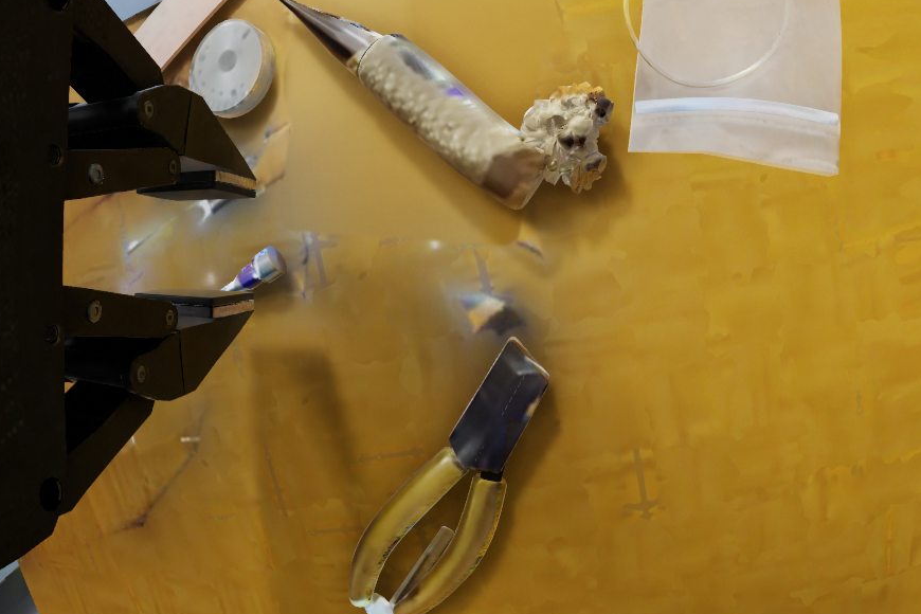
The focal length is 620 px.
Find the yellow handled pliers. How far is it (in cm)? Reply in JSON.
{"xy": [500, 399], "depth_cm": 18.5}
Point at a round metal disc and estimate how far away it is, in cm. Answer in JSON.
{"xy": [233, 56], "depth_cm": 19.2}
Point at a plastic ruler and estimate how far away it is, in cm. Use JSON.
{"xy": [186, 10], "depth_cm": 19.8}
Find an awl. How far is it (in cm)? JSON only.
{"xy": [545, 144], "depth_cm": 17.4}
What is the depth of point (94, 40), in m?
0.10
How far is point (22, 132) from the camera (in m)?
0.07
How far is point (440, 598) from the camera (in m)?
0.20
